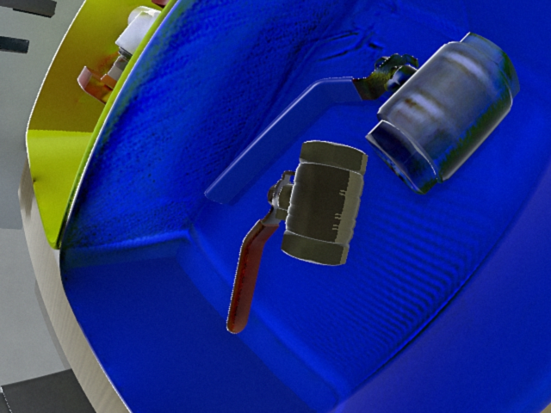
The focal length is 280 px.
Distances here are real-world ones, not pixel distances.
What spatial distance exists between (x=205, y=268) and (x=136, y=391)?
0.089 meters

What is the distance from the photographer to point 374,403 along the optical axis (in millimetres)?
98

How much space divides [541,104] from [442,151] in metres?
0.081

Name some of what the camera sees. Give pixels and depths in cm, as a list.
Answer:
- metal ball valve (412,138): 8.8 cm

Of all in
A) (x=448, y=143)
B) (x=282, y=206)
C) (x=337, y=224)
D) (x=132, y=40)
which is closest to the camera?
(x=448, y=143)

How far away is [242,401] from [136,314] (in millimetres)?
75

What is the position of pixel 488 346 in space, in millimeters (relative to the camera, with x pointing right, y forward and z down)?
(69, 65, 45)

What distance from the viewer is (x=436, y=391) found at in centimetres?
7.1

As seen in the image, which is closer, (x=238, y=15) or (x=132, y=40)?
(x=238, y=15)

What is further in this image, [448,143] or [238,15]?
[238,15]

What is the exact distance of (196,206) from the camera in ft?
0.564

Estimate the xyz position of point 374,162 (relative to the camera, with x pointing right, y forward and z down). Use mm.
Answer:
(48, 131, -22)

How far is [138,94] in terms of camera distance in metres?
0.109

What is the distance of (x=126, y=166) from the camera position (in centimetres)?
12.7

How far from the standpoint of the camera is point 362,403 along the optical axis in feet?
0.344

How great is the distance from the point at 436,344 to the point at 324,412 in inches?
3.05

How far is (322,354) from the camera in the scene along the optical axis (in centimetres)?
13.6

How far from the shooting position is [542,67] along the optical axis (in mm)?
75
